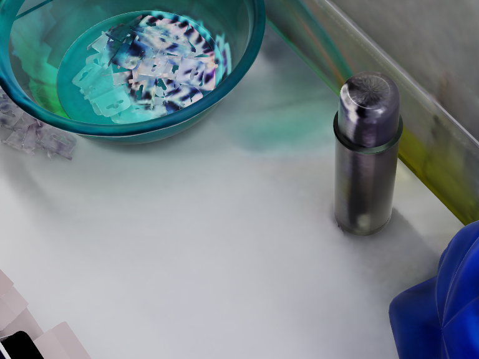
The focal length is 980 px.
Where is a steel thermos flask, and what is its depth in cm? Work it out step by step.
Pixel: (372, 189)
Opposite edges: (334, 171), (395, 176)
Apparent span = sqrt((395 - 334)**2 + (176 - 171)**2) = 61 px
Actual span ~ 6.7 cm
Depth = focal length * actual span / apparent span = 980 * 6.7 / 61 = 107.6 cm
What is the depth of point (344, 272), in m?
1.131
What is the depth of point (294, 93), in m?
1.277
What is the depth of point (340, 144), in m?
1.022
